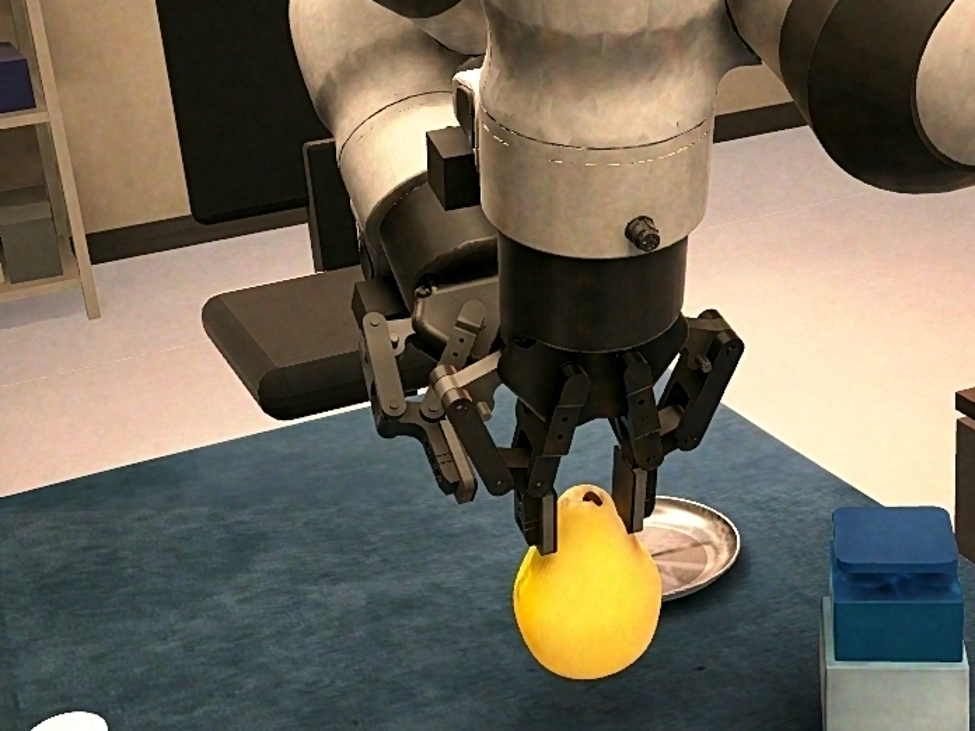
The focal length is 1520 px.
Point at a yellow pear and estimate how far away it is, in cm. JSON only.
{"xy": [579, 597], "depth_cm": 67.2}
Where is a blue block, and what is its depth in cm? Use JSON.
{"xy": [922, 593], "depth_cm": 74.7}
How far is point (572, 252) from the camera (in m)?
0.55
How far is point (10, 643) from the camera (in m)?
0.97
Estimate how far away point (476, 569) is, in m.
1.01
